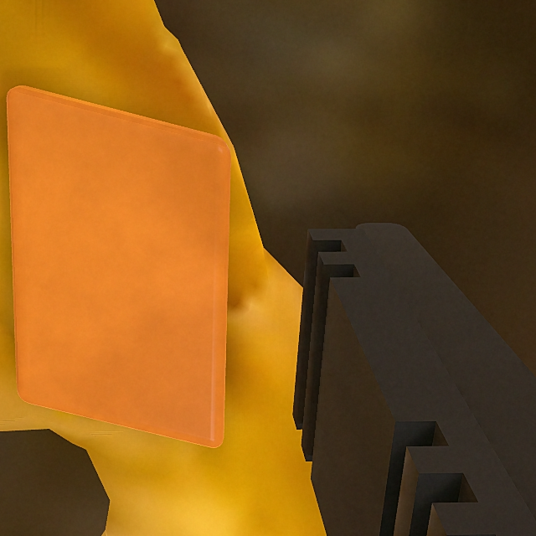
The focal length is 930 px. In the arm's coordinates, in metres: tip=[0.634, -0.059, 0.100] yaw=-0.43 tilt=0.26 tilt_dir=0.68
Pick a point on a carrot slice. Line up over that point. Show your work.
Carrot slice: at (96, 302)
Where the gripper would land: (91, 292)
Error right in the picture ≈ 0.000 m
Error up in the picture ≈ -0.001 m
Picture right, in the arm's axes = (cos(yaw), sin(yaw)) = (cos(-0.43), sin(-0.43)) = (0.909, -0.417)
Picture up, in the arm's axes = (-sin(yaw), cos(yaw)) = (0.417, 0.909)
Move = error right * picture right + error up * picture up = 0.000 * (0.909, -0.417) + (-0.001) * (0.417, 0.909) = (0.000, -0.001) m
Target = tip + move = (0.634, -0.059) + (0.000, -0.001) = (0.634, -0.060) m
Distance to move = sqrt(0.000^2 + (-0.001)^2) = 0.001 m
Already lined up (within 0.02 m)? 0.001 < 0.02, so yes
